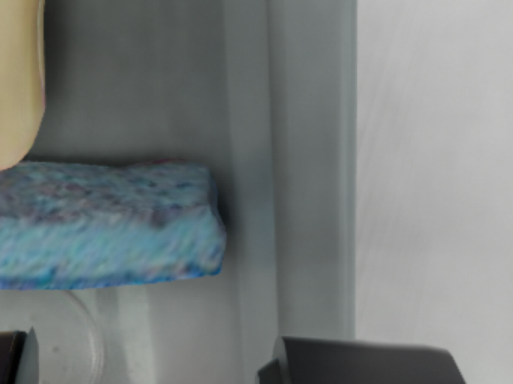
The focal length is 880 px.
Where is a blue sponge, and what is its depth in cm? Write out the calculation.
Location: (179, 236)
Endpoints: (98, 166), (100, 287)
Size in pixels = sqrt((100 - 98)**2 + (287 - 166)**2) = 121 px
True size ~ 3.2 cm
Distance from the camera = focal length * true size / size in pixels = 880 * 3.2 / 121 = 23.3 cm
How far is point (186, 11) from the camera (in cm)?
22.0
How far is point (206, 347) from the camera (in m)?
0.262
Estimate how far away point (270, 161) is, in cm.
17.6
